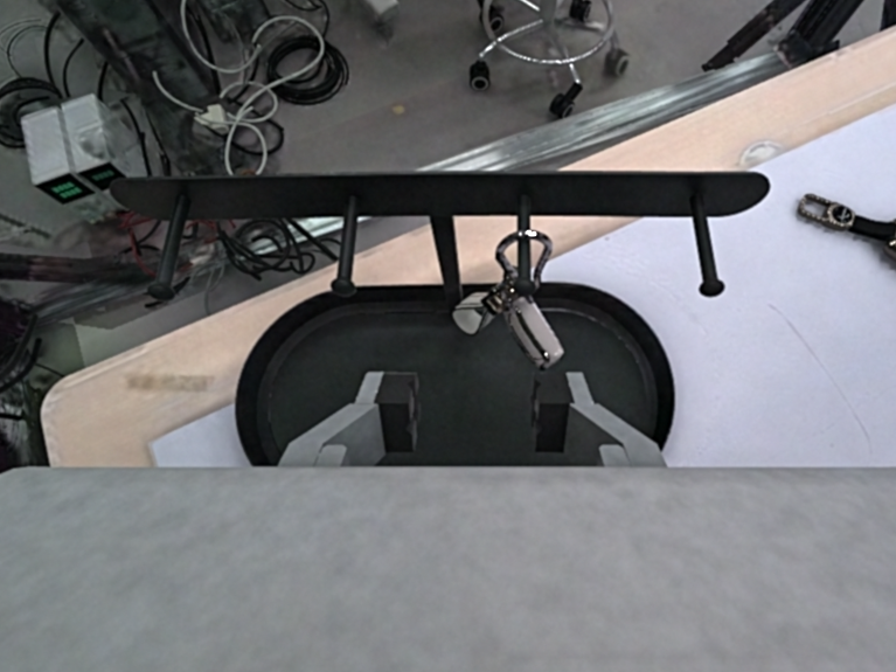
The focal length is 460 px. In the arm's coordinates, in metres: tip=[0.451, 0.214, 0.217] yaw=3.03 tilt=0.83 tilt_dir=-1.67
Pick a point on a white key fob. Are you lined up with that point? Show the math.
White key fob: at (518, 318)
Where the gripper would land if it went straight down: (479, 441)
Gap right in the picture: about 0.019 m
Gap up in the picture: about 0.046 m
Picture right, in the arm's axes = (cos(yaw), sin(yaw)) = (cos(3.03), sin(3.03)) = (-0.994, 0.111)
Picture up, in the arm's axes = (-sin(yaw), cos(yaw)) = (-0.111, -0.994)
Move = gap right * picture right + gap up * picture up = 0.019 * (-0.994, 0.111) + 0.046 * (-0.111, -0.994) = (-0.024, -0.044) m
Goal = tip + move = (0.451, 0.214) + (-0.024, -0.044) = (0.427, 0.170) m
Distance to move = sqrt((-0.024)^2 + (-0.044)^2) = 0.050 m
Lined up (within 0.02 m)? 0.050 >= 0.02, so no
